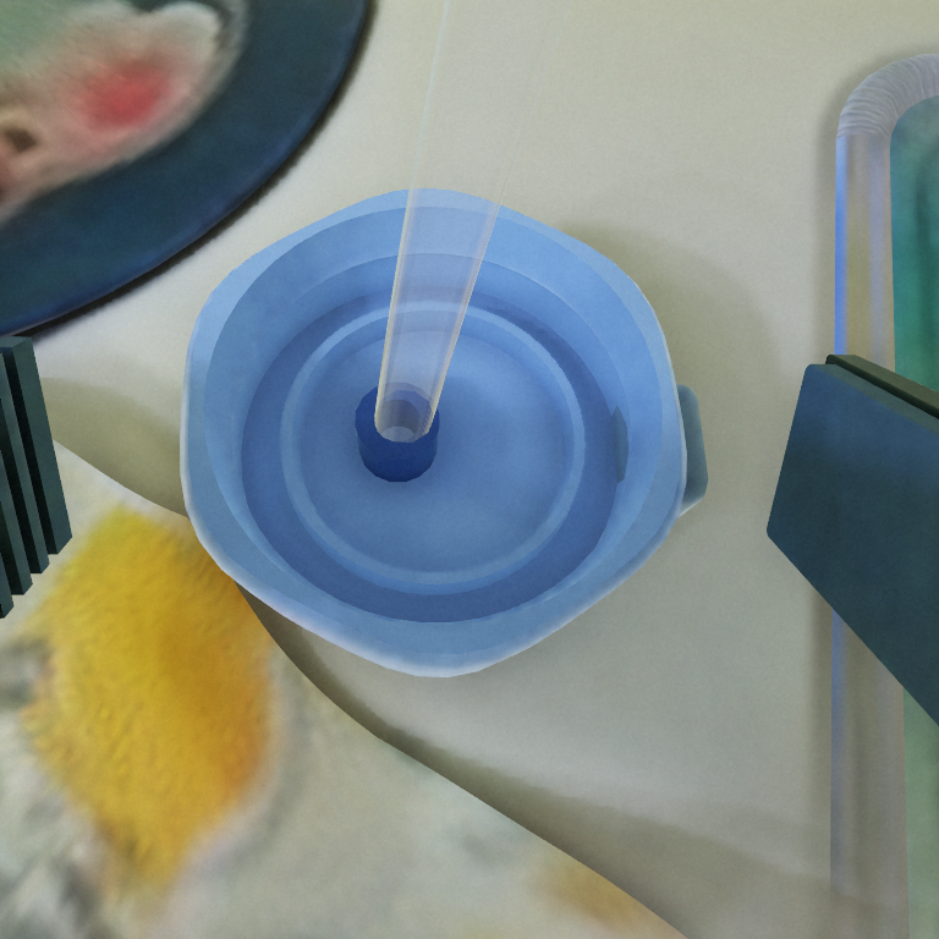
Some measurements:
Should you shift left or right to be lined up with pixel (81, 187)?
Left
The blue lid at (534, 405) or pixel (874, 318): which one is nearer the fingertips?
The blue lid
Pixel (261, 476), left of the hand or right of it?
Left
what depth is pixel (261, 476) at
Approximately 9.9 cm
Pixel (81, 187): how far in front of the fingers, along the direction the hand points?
Approximately 7.1 cm
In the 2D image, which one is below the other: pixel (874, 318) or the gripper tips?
The gripper tips
